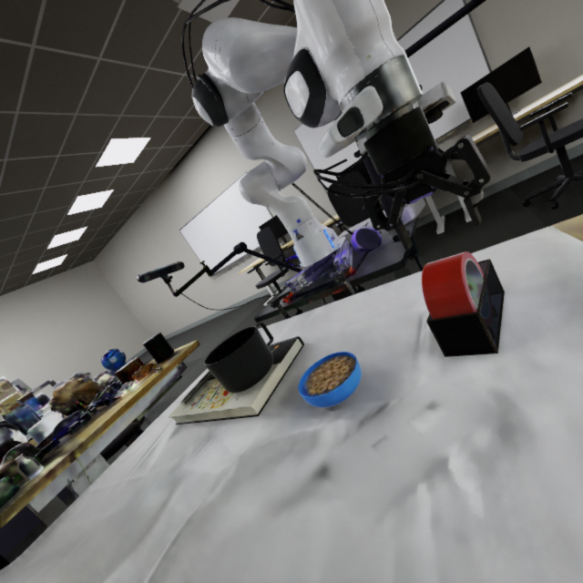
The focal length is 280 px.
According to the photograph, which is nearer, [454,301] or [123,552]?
[454,301]

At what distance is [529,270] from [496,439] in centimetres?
32.0

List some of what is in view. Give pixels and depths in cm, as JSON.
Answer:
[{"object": "black cylinder", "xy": [154, 347], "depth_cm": 107.8}, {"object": "book", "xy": [198, 408], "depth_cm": 60.3}, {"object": "red tape roll", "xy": [448, 281], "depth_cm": 34.2}, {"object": "blue bowl", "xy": [322, 377], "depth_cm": 43.1}, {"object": "black cup", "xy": [251, 352], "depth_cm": 53.8}]

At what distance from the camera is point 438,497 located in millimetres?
237

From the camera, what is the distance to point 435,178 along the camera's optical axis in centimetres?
35.0

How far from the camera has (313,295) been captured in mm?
934

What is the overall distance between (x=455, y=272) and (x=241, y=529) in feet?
1.245

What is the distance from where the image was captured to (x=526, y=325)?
0.350 meters

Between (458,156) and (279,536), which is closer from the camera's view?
(279,536)

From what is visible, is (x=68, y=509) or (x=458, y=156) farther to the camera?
(x=68, y=509)

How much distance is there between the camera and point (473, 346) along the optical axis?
0.349 meters

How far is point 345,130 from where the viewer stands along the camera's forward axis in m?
0.328

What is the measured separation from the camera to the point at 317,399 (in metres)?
0.389

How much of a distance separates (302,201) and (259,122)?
27.7 cm

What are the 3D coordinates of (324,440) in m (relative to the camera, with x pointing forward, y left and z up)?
(0.362, -0.042, -0.189)

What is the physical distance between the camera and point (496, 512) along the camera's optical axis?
207mm

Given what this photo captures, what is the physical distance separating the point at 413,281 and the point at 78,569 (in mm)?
748

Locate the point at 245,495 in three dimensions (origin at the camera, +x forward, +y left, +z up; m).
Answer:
(0.355, 0.057, -0.254)
